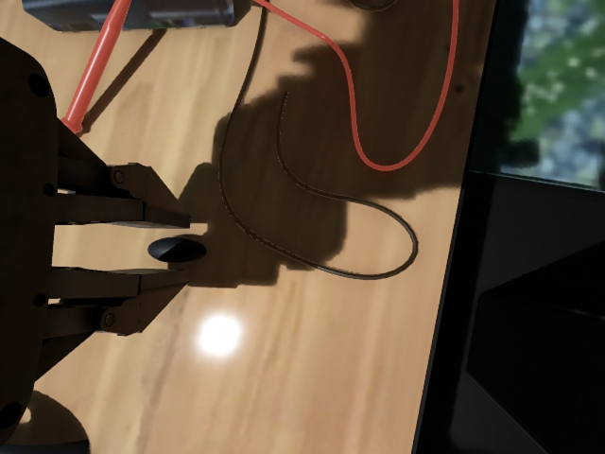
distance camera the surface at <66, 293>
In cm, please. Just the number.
9.1
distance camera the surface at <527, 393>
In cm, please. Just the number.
36.6
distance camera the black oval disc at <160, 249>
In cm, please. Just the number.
16.5
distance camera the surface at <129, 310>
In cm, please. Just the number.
11.8
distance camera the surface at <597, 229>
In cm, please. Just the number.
53.4
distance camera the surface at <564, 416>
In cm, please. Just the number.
30.5
